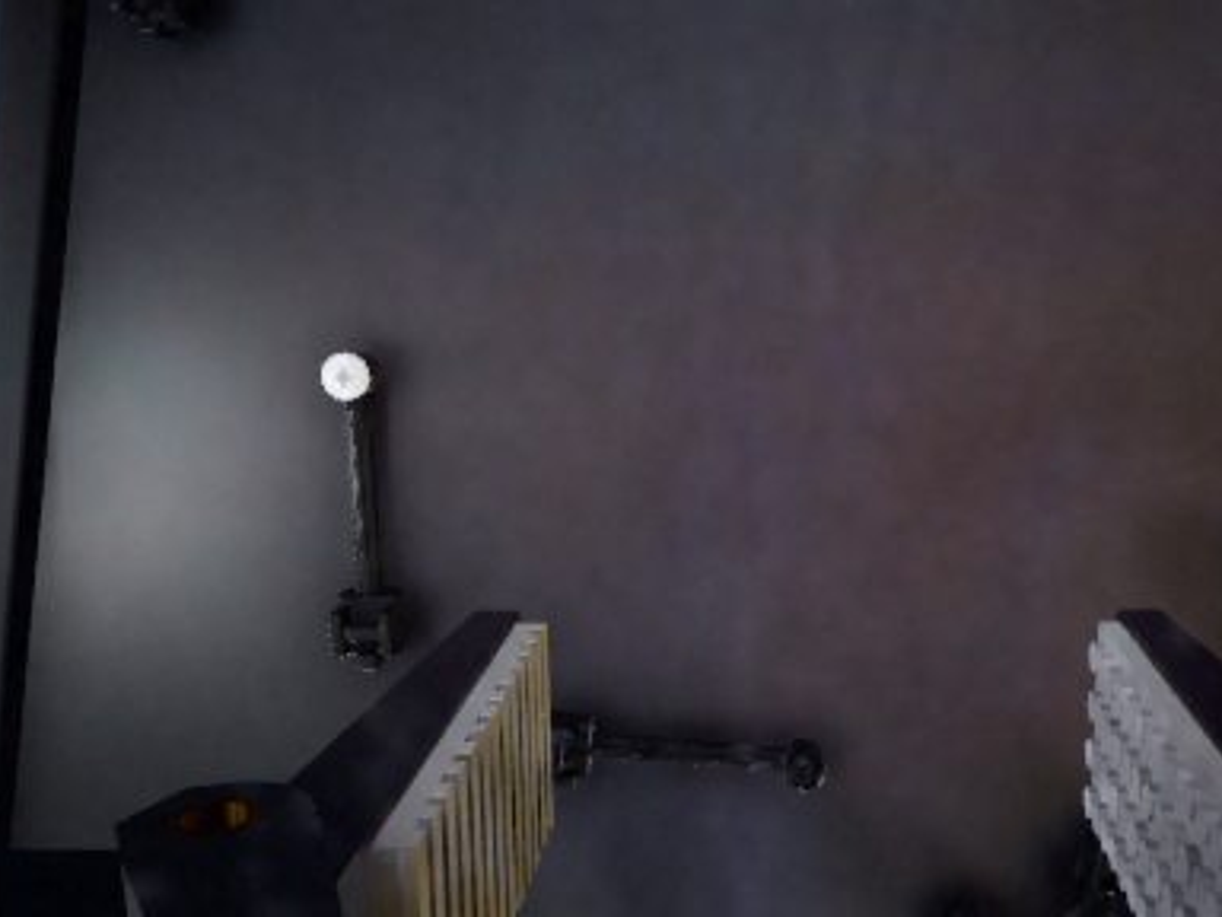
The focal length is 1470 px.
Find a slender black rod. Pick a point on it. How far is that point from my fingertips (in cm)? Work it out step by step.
Where the fingertips would meet: at (818, 713), depth ≈ 15.4 cm
Slender black rod: at (367, 625), depth ≈ 23.0 cm
Ahead = object depth - fingertip depth = 23.0 - 15.4 = 7.6 cm
Right of the fingertips ≈ -6.9 cm
Down from the fingertips ≈ -0.1 cm
Total distance = sqrt(ahead^2 + right^2 + down^2) = sqrt(7.6^2 + (-6.9)^2 + (-0.1)^2) = 10.3 cm
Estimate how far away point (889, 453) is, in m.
0.235
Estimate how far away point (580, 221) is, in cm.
22.8
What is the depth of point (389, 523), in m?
0.236
